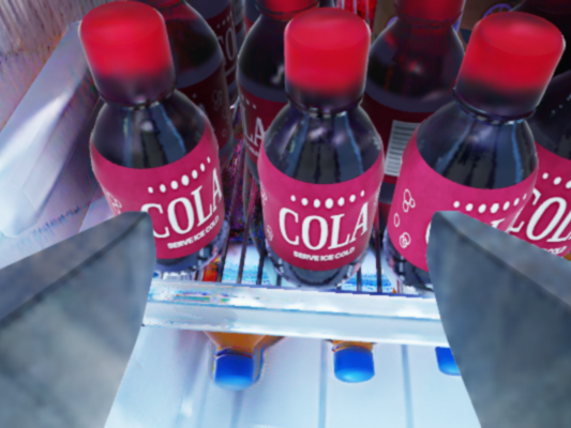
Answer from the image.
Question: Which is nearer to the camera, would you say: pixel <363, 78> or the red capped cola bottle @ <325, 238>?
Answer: Pixel <363, 78>

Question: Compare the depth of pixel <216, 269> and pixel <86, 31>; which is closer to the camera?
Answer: Pixel <86, 31>

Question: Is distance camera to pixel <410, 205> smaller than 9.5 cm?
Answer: No

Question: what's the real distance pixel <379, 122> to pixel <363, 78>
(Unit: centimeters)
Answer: 6.9 cm

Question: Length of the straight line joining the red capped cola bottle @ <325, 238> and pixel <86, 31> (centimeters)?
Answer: 11.2 cm

